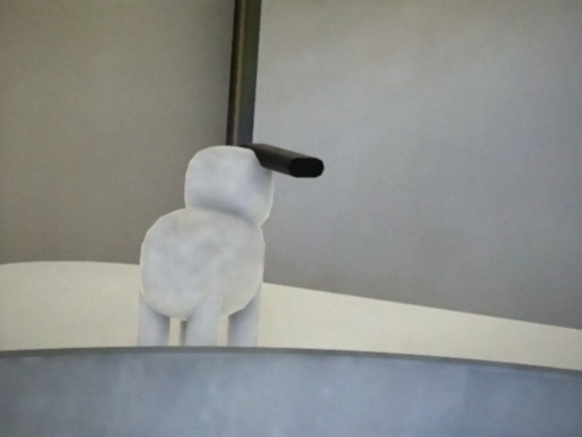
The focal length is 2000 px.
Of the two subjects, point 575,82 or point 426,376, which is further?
point 575,82

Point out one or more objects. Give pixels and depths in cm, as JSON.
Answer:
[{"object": "little toy", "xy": [196, 289], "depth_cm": 49.1}]

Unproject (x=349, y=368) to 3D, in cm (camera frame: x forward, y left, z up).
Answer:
(43.9, -1.3, -3.3)

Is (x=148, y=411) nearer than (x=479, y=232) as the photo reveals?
Yes

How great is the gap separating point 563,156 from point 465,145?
0.139ft

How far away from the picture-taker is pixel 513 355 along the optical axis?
56.8cm

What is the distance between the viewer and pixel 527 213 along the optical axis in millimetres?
818

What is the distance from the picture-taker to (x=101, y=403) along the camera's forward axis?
0.424 metres

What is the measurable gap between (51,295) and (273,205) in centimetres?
26.7

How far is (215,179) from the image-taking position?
509 millimetres

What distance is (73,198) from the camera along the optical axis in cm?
75.6

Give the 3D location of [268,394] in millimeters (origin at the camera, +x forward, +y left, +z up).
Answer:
(436, 5, -38)

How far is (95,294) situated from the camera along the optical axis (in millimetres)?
617

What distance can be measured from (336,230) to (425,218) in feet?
0.136

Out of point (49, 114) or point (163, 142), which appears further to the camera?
point (163, 142)

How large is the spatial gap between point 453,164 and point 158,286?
1.161 feet

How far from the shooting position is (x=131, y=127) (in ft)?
2.591

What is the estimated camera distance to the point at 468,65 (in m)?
0.822
